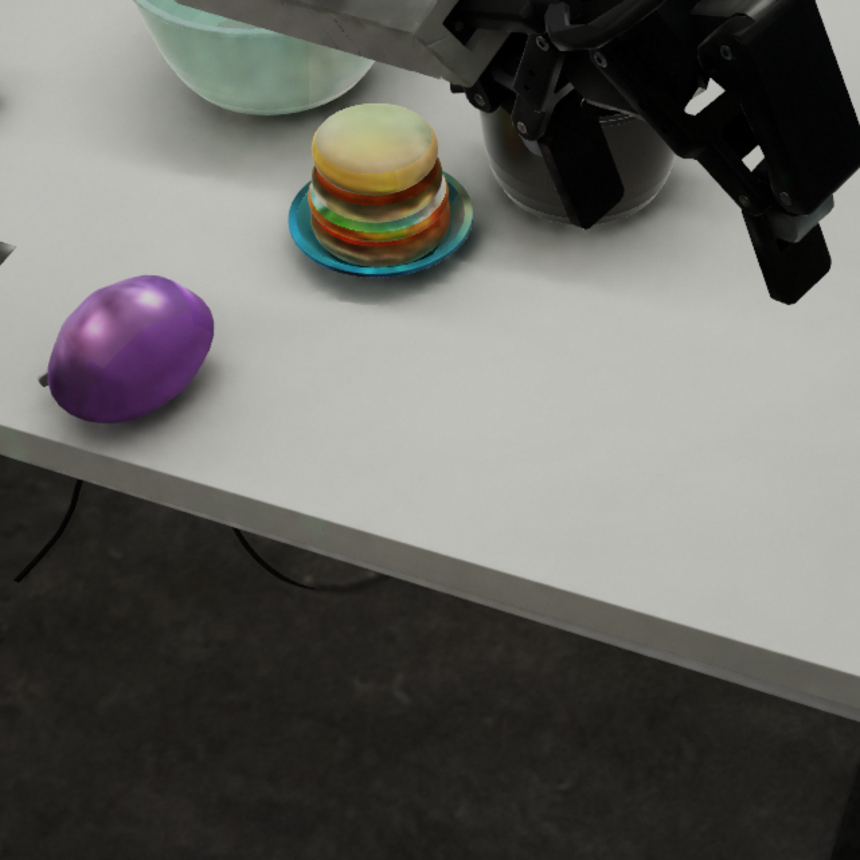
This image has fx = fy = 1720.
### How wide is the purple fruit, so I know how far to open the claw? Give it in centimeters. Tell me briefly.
The true width of the purple fruit is 8.0 cm.

